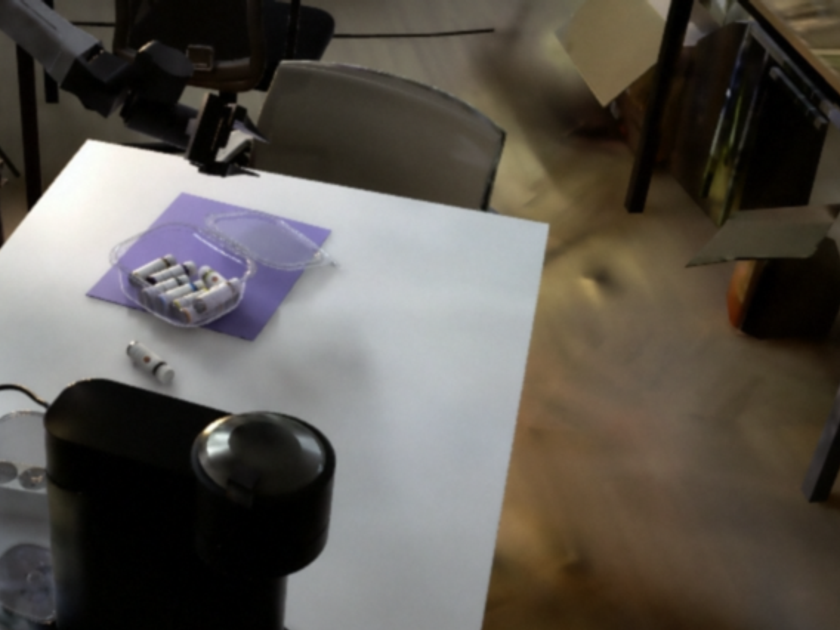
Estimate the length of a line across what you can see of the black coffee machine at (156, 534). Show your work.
Actual size ≈ 25.1 cm
Endpoints: (47, 503), (290, 573)
Apparent size = √((290 - 47)² + (573 - 503)²) = 253 px
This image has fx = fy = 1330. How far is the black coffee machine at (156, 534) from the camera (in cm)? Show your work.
Distance from the camera = focal length × actual size / apparent size = 1330 × 25.1 / 253 = 131.9 cm
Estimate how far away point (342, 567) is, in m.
1.551
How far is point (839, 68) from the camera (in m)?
2.716
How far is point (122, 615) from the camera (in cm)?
135.2
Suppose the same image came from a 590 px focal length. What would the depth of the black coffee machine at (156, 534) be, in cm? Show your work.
Distance from the camera = focal length × actual size / apparent size = 590 × 25.1 / 253 = 58.5 cm
